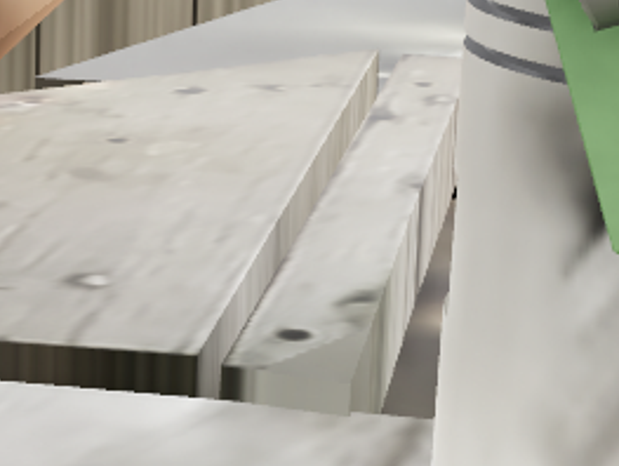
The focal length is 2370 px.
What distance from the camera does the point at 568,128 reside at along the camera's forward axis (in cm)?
26.7

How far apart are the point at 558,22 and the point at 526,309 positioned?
3.9 centimetres

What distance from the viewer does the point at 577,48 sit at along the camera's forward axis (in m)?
0.253

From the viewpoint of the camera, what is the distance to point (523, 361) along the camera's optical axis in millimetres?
277

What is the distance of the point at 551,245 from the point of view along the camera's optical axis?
27.1 cm

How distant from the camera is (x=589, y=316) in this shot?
0.269 metres

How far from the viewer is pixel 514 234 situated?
276 millimetres

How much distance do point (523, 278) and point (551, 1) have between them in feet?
0.123

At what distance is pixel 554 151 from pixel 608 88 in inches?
0.69

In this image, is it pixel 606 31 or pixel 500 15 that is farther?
pixel 500 15

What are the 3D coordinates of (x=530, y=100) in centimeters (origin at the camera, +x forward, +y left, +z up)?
(27.1, -2.5, 1.5)

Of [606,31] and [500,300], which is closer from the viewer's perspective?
[606,31]

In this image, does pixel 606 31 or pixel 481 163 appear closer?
pixel 606 31

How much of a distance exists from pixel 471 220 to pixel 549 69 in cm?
2.3

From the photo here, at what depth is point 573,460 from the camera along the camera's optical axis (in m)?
0.274

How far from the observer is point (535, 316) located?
274mm

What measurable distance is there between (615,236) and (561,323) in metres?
0.019

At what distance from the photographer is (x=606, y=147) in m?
0.254

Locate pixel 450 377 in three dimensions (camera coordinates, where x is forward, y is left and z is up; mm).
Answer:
(292, -17, -18)

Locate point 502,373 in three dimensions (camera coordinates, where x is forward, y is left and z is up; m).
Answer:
(0.280, -0.023, -0.016)
